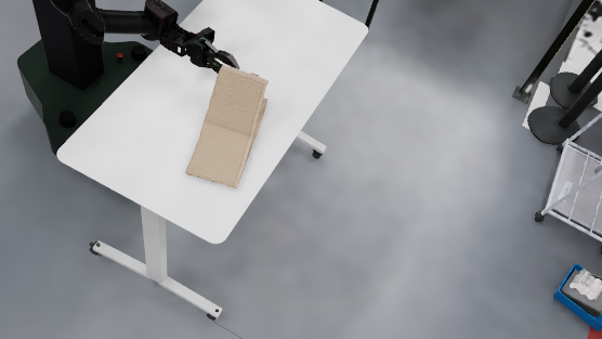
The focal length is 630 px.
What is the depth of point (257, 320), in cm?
266.0
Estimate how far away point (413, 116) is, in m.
3.42
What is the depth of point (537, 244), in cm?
319.1
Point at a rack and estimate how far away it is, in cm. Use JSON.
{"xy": [588, 181], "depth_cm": 292.2}
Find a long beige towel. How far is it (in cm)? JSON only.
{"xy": [228, 108], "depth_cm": 206.7}
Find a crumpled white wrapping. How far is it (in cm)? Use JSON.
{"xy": [580, 281], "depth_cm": 304.2}
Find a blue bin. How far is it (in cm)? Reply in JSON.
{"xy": [579, 310], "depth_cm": 298.7}
